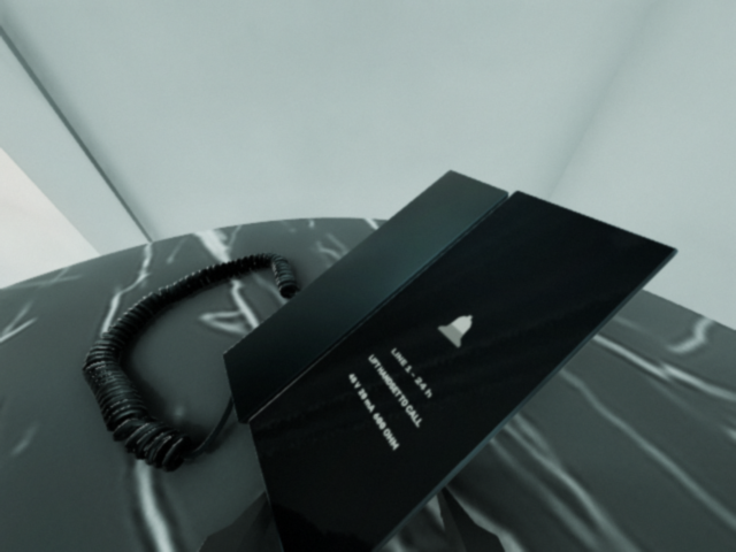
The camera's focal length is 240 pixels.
finger-to-black phone cord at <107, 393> gap	15.2 centimetres
the phone handset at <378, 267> depth along approach from the gripper tips	1.7 centimetres
fingertips to the surface at <446, 238>	13.1 centimetres
